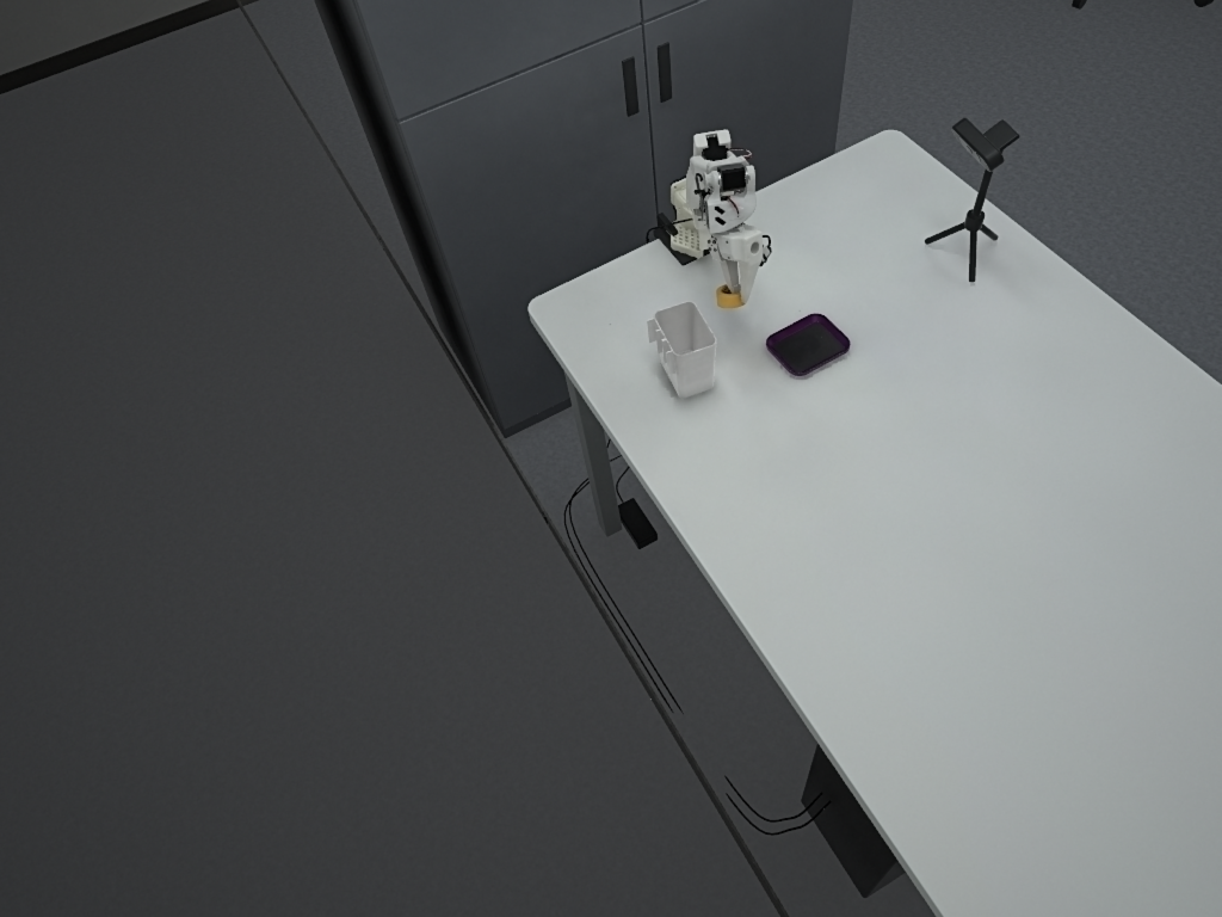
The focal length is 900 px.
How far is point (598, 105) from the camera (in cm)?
159.0
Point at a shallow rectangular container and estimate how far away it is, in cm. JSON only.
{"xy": [824, 339], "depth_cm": 134.4}
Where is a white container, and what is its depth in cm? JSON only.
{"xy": [686, 351], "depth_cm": 136.0}
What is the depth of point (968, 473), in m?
1.195
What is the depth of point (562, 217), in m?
1.737
